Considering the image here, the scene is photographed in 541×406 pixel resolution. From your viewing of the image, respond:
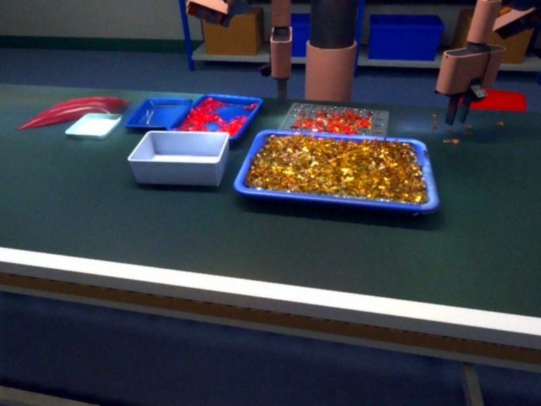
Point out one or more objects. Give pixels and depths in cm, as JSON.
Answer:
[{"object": "shallow white dish", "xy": [89, 121], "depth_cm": 105.4}, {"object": "plastic tub", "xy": [168, 163], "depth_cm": 76.6}]

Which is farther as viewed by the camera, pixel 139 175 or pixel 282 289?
pixel 139 175

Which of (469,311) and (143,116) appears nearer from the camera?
(469,311)

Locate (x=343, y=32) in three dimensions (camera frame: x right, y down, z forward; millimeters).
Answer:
(242, -564, 1271)

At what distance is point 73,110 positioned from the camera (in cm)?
106.7

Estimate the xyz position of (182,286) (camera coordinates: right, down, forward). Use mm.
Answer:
(-125, 119, 548)

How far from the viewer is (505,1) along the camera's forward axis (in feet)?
2.77

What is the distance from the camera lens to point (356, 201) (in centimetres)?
68.1

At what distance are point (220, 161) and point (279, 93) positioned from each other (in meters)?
0.31

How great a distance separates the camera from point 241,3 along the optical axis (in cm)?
94.6

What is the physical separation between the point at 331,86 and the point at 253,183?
77.2cm

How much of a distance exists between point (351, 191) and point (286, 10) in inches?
17.91

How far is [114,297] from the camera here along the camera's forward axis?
59.7 cm

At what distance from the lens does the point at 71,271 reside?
0.58m

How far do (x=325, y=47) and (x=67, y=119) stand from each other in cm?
83.9

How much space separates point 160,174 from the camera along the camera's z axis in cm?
78.7

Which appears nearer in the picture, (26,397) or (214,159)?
(214,159)

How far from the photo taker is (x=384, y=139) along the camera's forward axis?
0.85m
